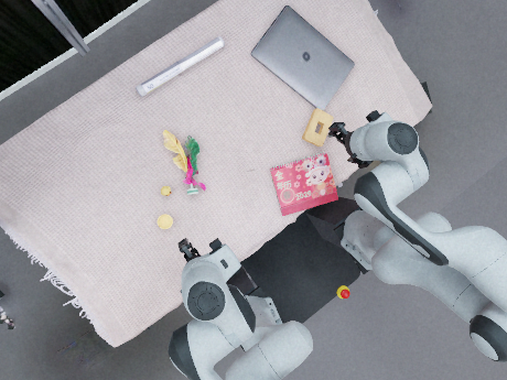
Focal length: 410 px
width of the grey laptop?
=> 0.7ft
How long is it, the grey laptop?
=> 1.0ft
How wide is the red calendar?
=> 0.7ft
